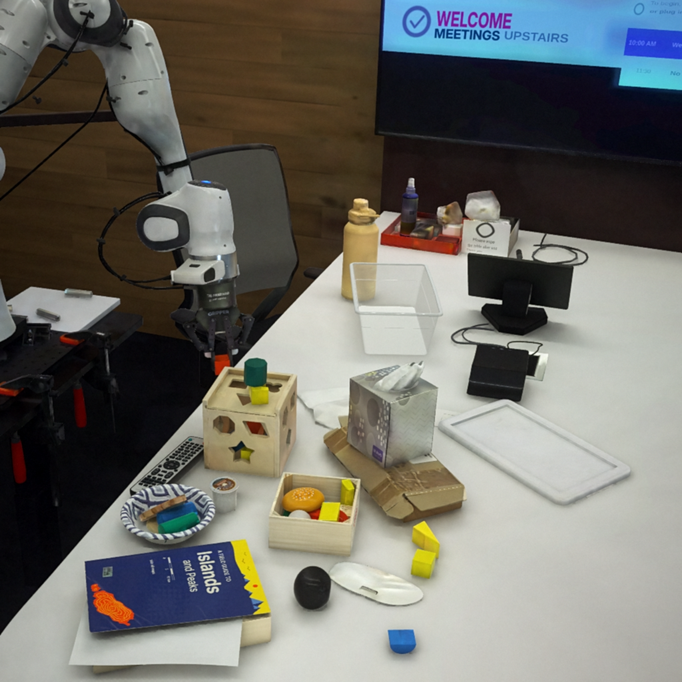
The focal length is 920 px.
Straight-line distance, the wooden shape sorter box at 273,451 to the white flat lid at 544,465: 0.5 m.
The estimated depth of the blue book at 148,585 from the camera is 1.3 m.
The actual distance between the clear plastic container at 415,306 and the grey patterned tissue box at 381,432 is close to 0.9 m.
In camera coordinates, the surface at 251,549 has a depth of 1.5 m.
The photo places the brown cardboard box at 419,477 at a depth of 1.6 m.
